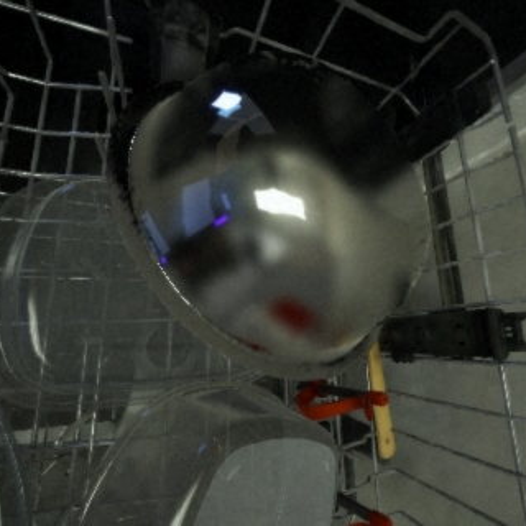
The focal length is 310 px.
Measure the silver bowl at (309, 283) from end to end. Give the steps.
True span ≈ 23.2 cm
Edge pixels: (203, 74), (350, 368)
Span in the image = sqrt((350 - 203)^2 + (368 - 74)^2) = 329 px
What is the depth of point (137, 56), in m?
0.723
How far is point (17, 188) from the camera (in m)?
0.519
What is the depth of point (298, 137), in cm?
16.1
